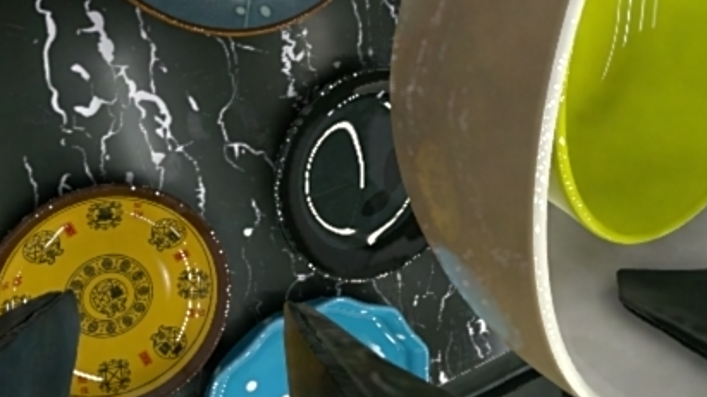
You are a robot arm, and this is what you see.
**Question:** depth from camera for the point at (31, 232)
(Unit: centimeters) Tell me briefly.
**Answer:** Depth: 29.8 centimeters.

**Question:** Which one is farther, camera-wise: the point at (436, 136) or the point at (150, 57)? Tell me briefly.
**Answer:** Farther: the point at (150, 57)

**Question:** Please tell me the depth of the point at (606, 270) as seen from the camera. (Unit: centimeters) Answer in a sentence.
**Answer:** It's 23.3 centimeters away.

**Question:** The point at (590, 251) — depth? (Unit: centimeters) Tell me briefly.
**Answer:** 23.7 centimeters or so.

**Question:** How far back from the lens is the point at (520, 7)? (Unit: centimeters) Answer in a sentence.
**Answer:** The depth is 10.9 centimeters.

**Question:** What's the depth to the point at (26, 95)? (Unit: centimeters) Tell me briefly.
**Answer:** 29.1 centimeters.

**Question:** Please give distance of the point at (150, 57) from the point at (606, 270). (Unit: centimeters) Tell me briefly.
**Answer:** Around 25.0 centimeters, point to point.

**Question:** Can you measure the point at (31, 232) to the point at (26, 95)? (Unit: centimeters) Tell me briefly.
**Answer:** approx 7.7 centimeters

